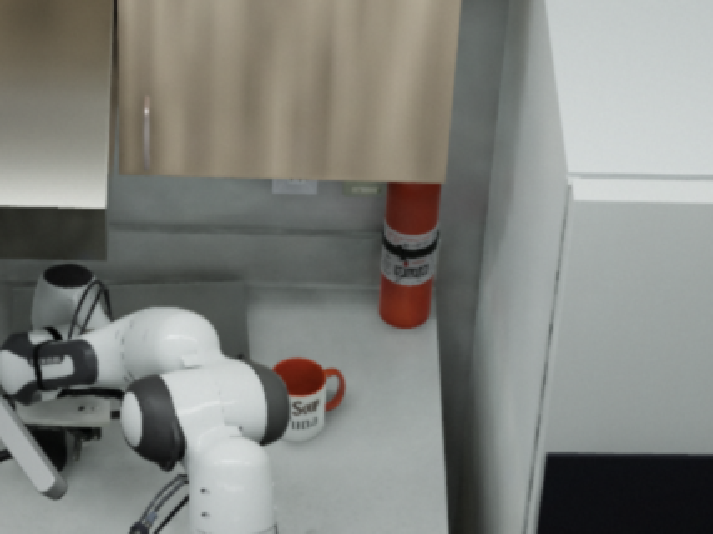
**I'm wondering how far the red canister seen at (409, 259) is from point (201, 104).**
approximately 62 centimeters

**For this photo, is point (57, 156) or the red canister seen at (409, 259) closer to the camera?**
point (57, 156)

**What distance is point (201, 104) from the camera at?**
approximately 392 centimeters

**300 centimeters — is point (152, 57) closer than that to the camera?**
no

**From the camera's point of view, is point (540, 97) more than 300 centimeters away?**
yes

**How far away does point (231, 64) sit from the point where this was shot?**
approximately 388 centimeters

